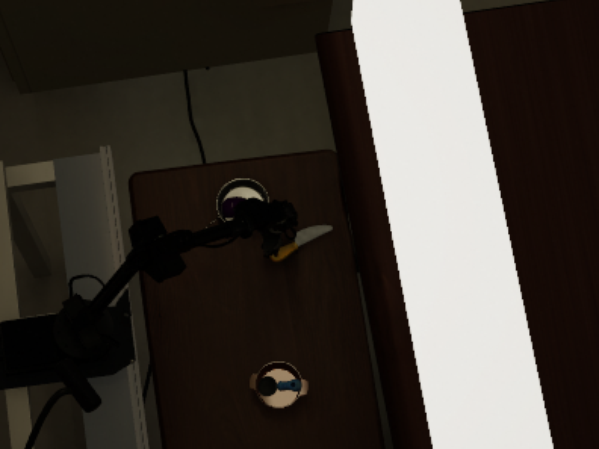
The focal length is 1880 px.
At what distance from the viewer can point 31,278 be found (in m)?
4.138

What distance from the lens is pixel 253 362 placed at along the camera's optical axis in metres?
3.392

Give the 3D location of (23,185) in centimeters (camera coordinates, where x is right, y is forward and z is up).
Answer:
(-51.3, 347.5, 7.3)

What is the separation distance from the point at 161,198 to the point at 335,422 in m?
0.525

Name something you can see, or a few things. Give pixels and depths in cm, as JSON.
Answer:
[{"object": "knife", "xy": [303, 238], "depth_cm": 344.7}, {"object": "silver pot", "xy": [230, 188], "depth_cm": 347.4}, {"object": "blue-handled utensil", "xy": [270, 384], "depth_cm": 337.6}]

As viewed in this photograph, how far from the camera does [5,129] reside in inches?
166.55

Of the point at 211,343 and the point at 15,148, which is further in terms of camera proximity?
the point at 15,148

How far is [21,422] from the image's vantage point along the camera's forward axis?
10.879 feet

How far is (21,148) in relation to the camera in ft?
13.839

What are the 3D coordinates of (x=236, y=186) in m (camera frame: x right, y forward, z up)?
(-0.116, 3.477, 0.070)

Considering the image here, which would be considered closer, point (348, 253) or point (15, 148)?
point (348, 253)

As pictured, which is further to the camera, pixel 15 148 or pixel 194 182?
pixel 15 148

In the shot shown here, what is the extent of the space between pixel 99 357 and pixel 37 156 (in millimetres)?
996

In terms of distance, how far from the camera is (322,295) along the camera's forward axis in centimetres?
342.5

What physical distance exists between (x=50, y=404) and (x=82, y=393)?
0.054 meters

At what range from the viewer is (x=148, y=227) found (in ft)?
10.081

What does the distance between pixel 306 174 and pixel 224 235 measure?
374mm

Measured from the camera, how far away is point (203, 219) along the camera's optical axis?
11.357 feet
